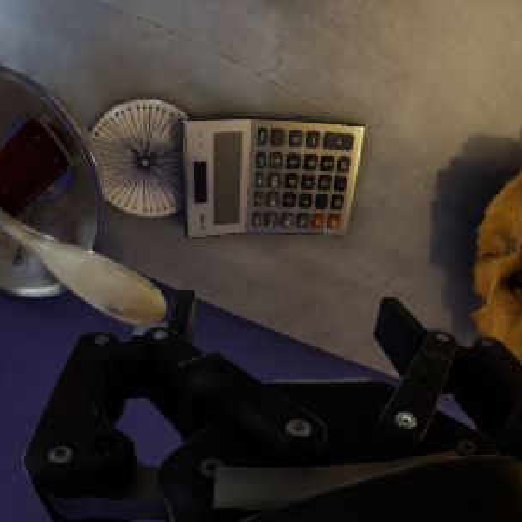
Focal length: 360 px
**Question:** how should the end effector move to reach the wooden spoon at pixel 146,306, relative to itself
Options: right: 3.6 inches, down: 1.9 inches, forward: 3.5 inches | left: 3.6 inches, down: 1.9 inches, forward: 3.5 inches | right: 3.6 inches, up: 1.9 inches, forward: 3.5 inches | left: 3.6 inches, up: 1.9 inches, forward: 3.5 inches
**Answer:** left: 3.6 inches, down: 1.9 inches, forward: 3.5 inches

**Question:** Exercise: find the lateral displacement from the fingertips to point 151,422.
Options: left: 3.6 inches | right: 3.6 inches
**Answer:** left: 3.6 inches

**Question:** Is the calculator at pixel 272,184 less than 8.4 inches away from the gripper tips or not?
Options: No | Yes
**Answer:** Yes

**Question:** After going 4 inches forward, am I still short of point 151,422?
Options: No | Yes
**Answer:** No

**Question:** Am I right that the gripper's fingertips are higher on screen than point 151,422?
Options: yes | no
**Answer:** yes

